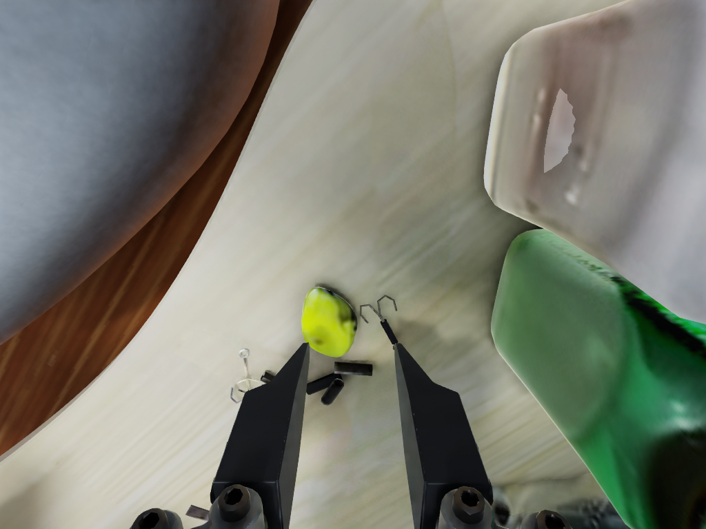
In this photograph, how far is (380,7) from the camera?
12.7cm

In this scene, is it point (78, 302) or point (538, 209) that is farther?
point (78, 302)

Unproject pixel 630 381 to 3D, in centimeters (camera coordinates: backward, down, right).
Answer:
(-9.4, 2.7, 6.4)

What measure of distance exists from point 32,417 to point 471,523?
26.29 inches

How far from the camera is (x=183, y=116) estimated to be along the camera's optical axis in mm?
198

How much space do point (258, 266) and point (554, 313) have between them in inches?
4.17

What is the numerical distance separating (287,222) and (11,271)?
13.9 centimetres

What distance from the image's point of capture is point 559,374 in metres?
0.121

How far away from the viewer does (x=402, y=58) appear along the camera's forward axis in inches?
5.24

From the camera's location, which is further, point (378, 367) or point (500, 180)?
point (378, 367)

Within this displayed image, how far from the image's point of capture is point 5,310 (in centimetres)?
21.3

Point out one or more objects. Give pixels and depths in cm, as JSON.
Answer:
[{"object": "yellow lure", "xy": [338, 321], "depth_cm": 15.9}, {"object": "small hook", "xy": [382, 323], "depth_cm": 16.8}, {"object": "dark hexagonal tube", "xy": [343, 368], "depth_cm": 17.5}]

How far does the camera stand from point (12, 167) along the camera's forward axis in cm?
15.6

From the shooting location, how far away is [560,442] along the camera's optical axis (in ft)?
0.657

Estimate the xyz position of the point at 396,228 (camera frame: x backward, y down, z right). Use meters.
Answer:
(-0.156, -0.014, 0.016)

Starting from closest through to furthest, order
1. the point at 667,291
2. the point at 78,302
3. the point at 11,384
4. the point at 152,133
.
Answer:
the point at 667,291, the point at 152,133, the point at 78,302, the point at 11,384

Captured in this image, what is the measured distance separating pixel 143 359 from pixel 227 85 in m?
0.153

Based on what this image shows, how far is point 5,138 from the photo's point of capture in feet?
0.492
